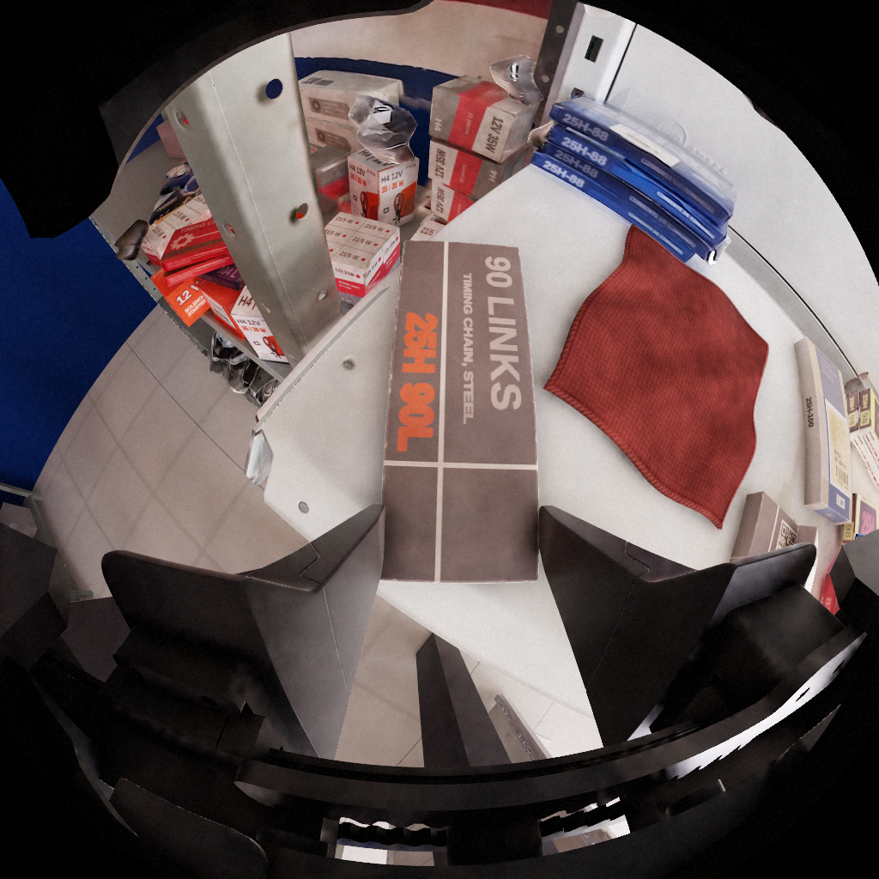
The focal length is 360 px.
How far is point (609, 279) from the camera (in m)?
0.16
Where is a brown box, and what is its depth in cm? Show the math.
Location: (463, 420)
Edge pixels: (387, 411), (535, 413)
Size in the image = √((535 - 387)² + (413 - 411)²) = 148 px
Physical size ≈ 4.9 cm
Distance = focal length · physical size / size in the image = 360 · 4.9 / 148 = 11.9 cm
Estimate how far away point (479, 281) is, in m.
0.13
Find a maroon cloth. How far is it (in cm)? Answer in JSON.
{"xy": [635, 353], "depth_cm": 15.2}
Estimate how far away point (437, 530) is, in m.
0.11
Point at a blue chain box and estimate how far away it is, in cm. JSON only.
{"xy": [657, 161], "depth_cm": 14.0}
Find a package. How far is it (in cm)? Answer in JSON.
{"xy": [386, 131], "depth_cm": 24.7}
